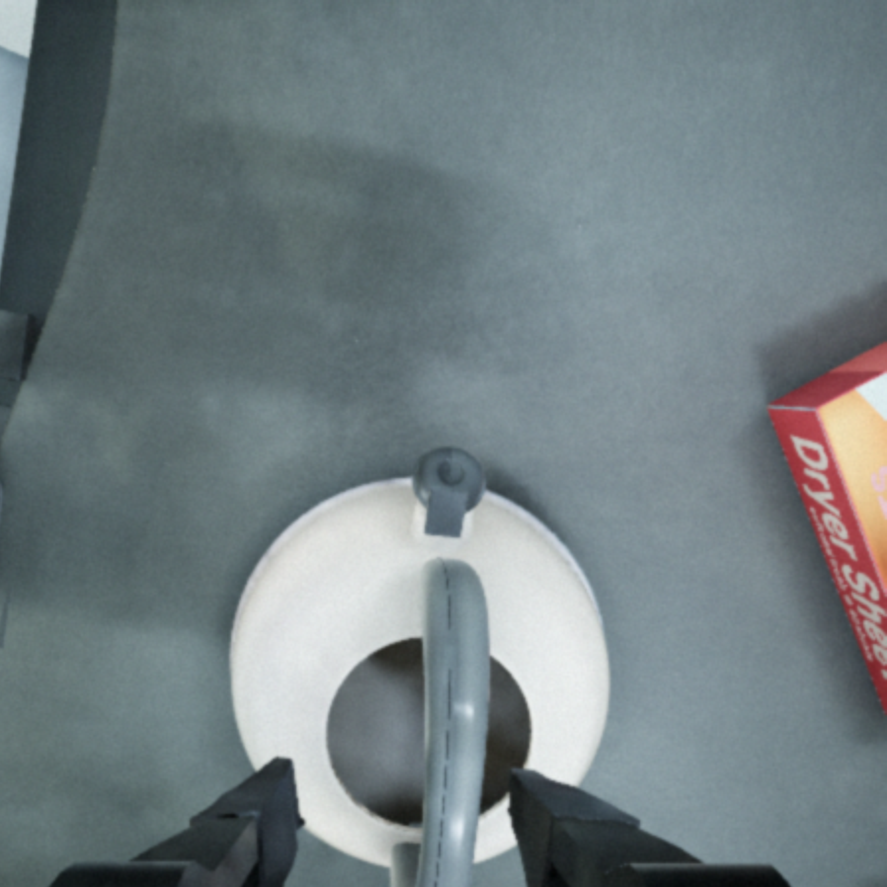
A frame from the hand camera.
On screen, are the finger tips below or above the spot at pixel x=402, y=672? below
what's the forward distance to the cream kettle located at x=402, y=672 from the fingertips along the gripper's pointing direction 0.10 meters
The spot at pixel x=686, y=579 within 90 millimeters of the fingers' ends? no
